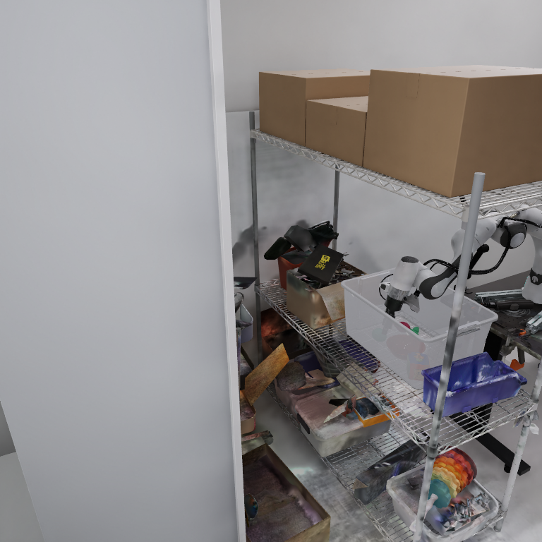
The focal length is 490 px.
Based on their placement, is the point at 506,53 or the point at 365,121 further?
the point at 506,53

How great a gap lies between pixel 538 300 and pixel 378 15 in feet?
5.232

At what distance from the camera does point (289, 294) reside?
7.837 ft

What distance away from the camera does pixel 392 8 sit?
248.7 cm

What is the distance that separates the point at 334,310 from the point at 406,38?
1513mm

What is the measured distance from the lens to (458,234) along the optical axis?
79.93 inches

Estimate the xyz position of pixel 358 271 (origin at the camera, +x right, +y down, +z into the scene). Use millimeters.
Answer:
(424, 2, 2392)

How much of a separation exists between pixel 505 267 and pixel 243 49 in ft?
8.335

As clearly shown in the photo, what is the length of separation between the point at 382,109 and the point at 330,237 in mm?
1144

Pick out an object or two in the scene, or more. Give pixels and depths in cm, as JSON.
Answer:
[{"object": "carton", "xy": [294, 91], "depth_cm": 197.4}, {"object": "black box", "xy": [327, 262], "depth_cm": 232.3}]

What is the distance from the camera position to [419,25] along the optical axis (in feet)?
8.489

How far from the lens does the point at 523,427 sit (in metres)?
1.878

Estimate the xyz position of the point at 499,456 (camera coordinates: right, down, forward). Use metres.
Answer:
(1.121, 0.909, 2.415)

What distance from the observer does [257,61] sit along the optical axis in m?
2.312

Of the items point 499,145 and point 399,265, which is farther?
point 399,265

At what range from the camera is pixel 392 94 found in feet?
4.843

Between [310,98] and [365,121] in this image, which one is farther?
[310,98]

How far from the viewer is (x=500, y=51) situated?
9.413ft
